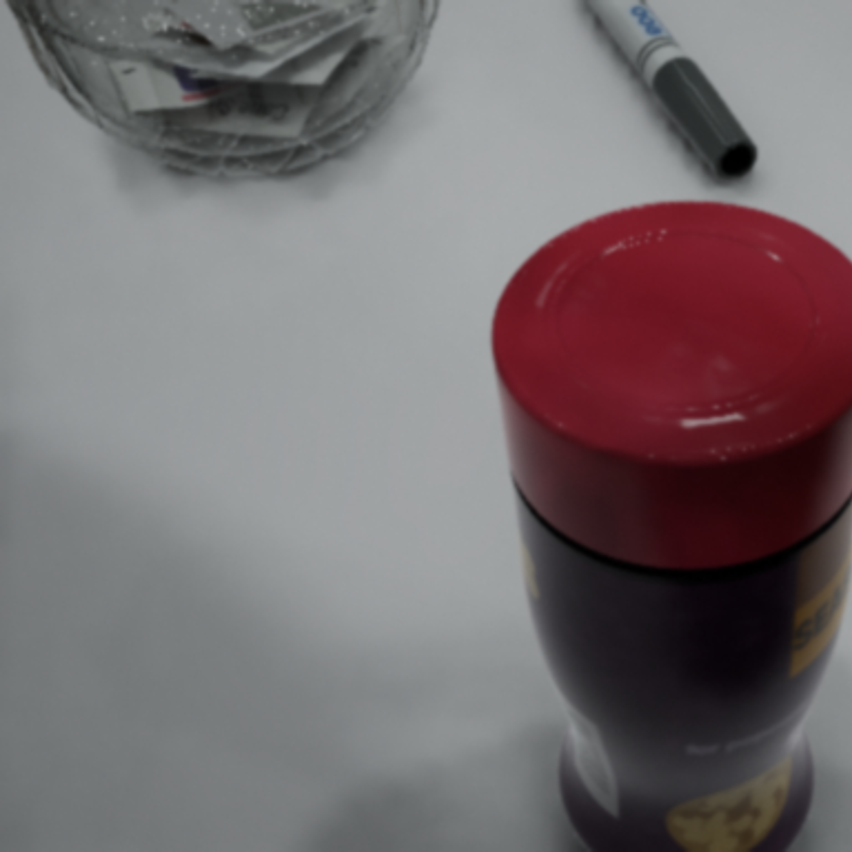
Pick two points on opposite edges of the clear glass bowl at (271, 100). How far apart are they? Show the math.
Real size ≈ 9.5 cm
Opposite edges: (64, 97), (407, 84)
Apparent size = sqrt((407 - 64)^2 + (97 - 84)^2) = 343 px
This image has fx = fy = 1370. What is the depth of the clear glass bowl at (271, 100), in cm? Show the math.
Distance from the camera = focal length * real size / apparent size = 1370 * 9.5 / 343 = 37.9 cm
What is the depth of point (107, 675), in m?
0.288
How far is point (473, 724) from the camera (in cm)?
27.4
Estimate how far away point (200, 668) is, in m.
0.287
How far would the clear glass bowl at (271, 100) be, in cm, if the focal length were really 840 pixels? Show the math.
Distance from the camera = focal length * real size / apparent size = 840 * 9.5 / 343 = 23.3 cm
